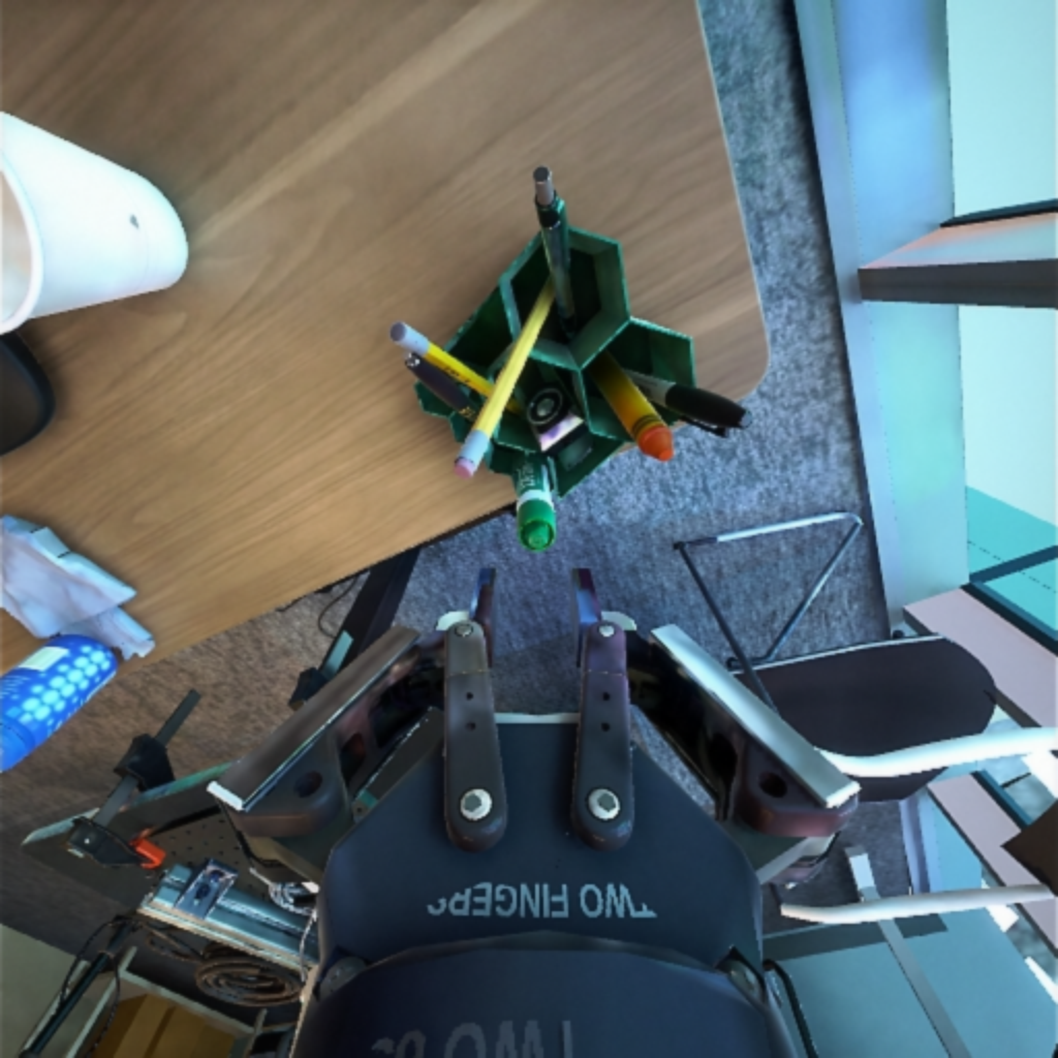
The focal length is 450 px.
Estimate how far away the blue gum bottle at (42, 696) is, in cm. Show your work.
Actual size ≈ 5.6 cm
Edges: (14, 667), (64, 720)
Size in pixels = √((64 - 14)² + (720 - 667)²) = 73 px
Distance = focal length × actual size / size in pixels = 450 × 5.6 / 73 = 34.5 cm
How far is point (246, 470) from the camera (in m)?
0.322
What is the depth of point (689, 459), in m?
1.096
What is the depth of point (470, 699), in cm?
11.3
